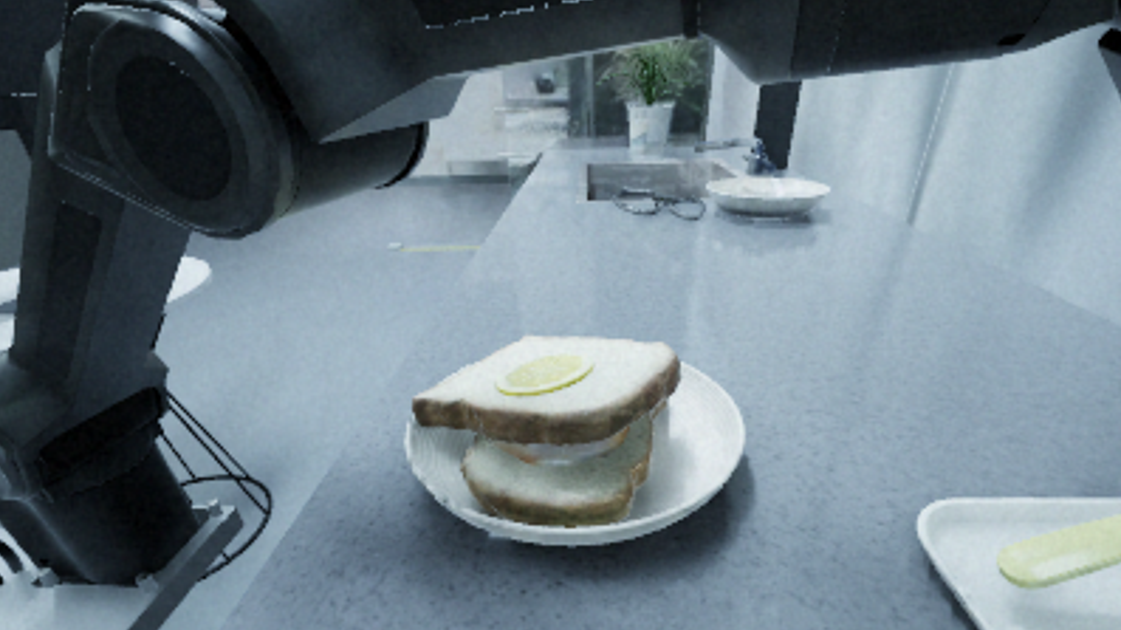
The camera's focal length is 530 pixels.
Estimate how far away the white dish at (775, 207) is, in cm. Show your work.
True span ~ 16.5 cm
Edge pixels: (712, 199), (820, 199)
Span in the image = 820 - 712 = 108 px
Depth = focal length * true span / span in the image = 530 * 16.5 / 108 = 81.0 cm
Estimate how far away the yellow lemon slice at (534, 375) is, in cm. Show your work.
True span ~ 5.6 cm
Edge pixels: (494, 386), (592, 362)
Span in the image = sqrt((592 - 494)**2 + (386 - 362)**2) = 101 px
Depth = focal length * true span / span in the image = 530 * 5.6 / 101 = 29.4 cm
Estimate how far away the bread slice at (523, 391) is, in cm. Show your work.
True span ~ 14.7 cm
Edge pixels: (426, 391), (674, 391)
Span in the image = 674 - 426 = 248 px
Depth = focal length * true span / span in the image = 530 * 14.7 / 248 = 31.4 cm
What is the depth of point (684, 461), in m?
0.31
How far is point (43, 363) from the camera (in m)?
0.27
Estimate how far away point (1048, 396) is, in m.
0.38
